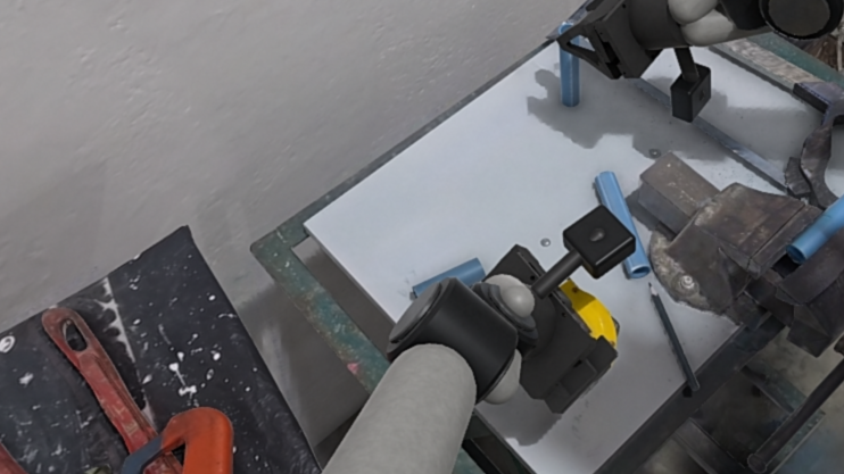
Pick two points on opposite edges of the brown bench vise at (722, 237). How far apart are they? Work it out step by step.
Actual size: about 12.5 cm
Opposite edges: (700, 310), (739, 183)
Size in the image = sqrt((739 - 700)^2 + (310 - 183)^2) = 133 px
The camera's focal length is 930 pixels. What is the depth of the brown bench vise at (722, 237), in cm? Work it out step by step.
Depth = focal length * actual size / size in the image = 930 * 12.5 / 133 = 87.4 cm
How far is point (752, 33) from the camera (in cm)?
79.6
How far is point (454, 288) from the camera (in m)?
0.554
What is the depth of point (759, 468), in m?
0.723
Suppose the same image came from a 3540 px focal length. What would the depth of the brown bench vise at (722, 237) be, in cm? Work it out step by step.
Depth = focal length * actual size / size in the image = 3540 * 12.5 / 133 = 332.7 cm
